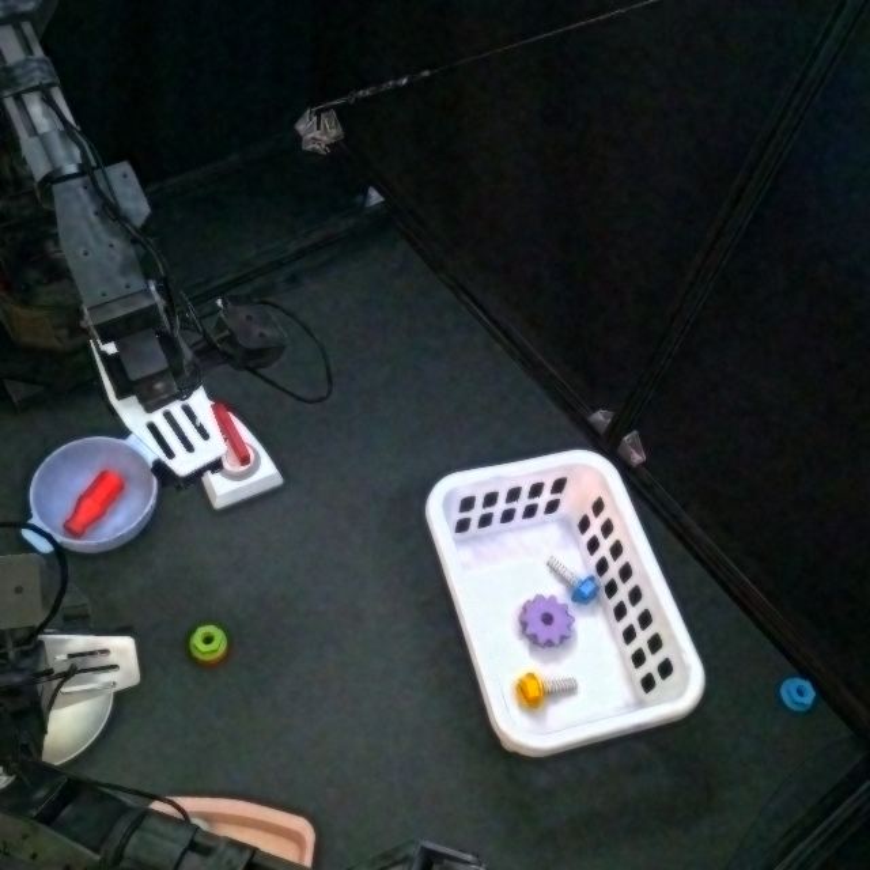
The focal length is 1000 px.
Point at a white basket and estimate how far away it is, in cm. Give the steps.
Position in the image: (503, 583)
Edges: (523, 460), (610, 738)
Span in pixels = √((610 − 523)² + (738 − 460)²) = 291 px
Real span ≈ 27.5 cm
Depth = focal length × real span ÷ span in pixels = 1000 × 27.5 ÷ 291 = 94.5 cm
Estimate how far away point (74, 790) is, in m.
0.604
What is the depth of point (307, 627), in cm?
98.4
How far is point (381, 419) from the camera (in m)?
1.127
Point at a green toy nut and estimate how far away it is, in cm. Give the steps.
Position in the image: (196, 642)
Edges: (190, 642), (227, 642)
Span in pixels = 227 − 190 = 37 px
Real span ≈ 3.5 cm
Depth = focal length × real span ÷ span in pixels = 1000 × 3.5 ÷ 37 = 94.6 cm
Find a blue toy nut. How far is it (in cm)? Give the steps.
Position in the image: (787, 691)
Edges: (780, 694), (815, 694)
Span in pixels = 815 − 780 = 35 px
Real span ≈ 3.4 cm
Depth = focal length × real span ÷ span in pixels = 1000 × 3.4 ÷ 35 = 97.1 cm
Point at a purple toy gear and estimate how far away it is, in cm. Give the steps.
Position in the image: (536, 608)
Edges: (523, 605), (568, 636)
Span in pixels = √((568 − 523)² + (636 − 605)²) = 55 px
Real span ≈ 5.3 cm
Depth = focal length × real span ÷ span in pixels = 1000 × 5.3 ÷ 55 = 96.4 cm
